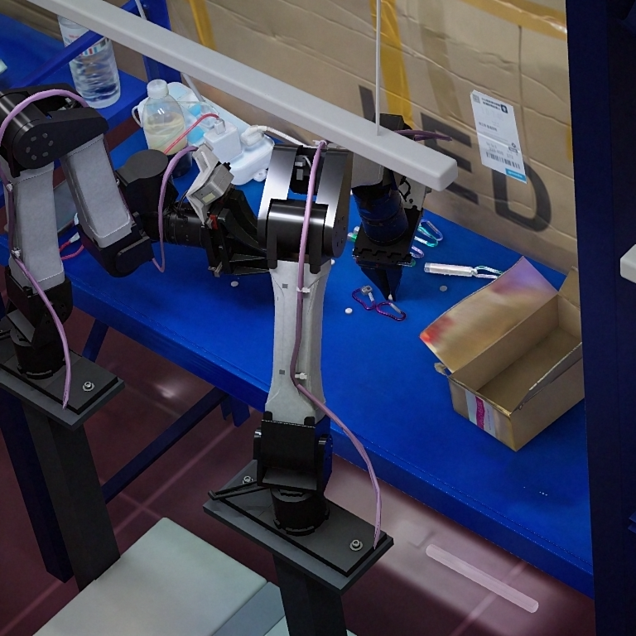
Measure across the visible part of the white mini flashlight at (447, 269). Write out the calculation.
Physical span ≈ 7.2 cm
Edges: (424, 267), (477, 272)
Apparent span = √((477 − 424)² + (272 − 267)²) = 53 px
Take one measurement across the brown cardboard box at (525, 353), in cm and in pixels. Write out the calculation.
Physical span ≈ 19.0 cm
Edges: (479, 289), (566, 410)
Apparent span = √((566 − 479)² + (410 − 289)²) = 149 px
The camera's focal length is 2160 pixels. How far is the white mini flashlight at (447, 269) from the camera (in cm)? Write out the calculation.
Distance = focal length × physical span ÷ apparent span = 2160 × 7.2 ÷ 53 = 293.4 cm
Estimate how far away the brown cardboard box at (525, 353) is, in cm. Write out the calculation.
Distance = focal length × physical span ÷ apparent span = 2160 × 19.0 ÷ 149 = 275.4 cm
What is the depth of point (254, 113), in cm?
319.5
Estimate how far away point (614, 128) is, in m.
1.973
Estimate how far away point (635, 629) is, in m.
2.498
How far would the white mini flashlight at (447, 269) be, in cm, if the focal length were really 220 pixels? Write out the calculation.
Distance = focal length × physical span ÷ apparent span = 220 × 7.2 ÷ 53 = 29.9 cm
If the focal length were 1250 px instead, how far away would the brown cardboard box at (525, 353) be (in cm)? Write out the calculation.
Distance = focal length × physical span ÷ apparent span = 1250 × 19.0 ÷ 149 = 159.4 cm
